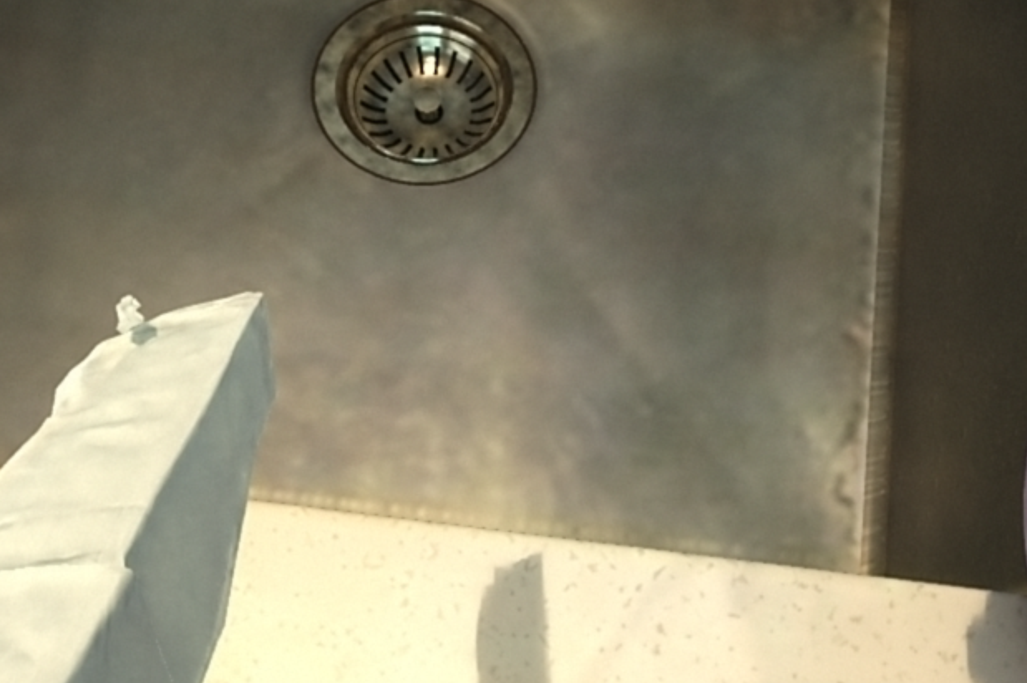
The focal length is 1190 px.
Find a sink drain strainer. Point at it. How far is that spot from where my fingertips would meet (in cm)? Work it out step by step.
Where the fingertips would meet: at (727, 369), depth ≈ 13.7 cm
Sink drain strainer: at (417, 113), depth ≈ 61.2 cm
Ahead = object depth − fingertip depth = 61.2 − 13.7 = 47.5 cm
Right of the fingertips ≈ -12.0 cm
Down from the fingertips ≈ -18.2 cm
Total distance = √(ahead² + right² + down²) = √(47.5² + (-12.0)² + (-18.2)²) = 52.3 cm
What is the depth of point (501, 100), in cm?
59.9
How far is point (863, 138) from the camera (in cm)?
59.9
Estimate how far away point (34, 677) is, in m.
0.08
